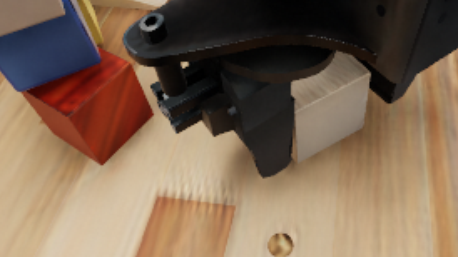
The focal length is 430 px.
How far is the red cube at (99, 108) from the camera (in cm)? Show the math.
Real span: about 3.2 cm
Edges: (72, 73), (125, 141)
Span in the image = sqrt((125 - 72)^2 + (141 - 73)^2) = 86 px
Depth = focal length * real span / span in the image = 430 * 3.2 / 86 = 16.0 cm
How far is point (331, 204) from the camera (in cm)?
13.8
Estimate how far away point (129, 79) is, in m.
0.15
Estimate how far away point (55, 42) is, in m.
0.14
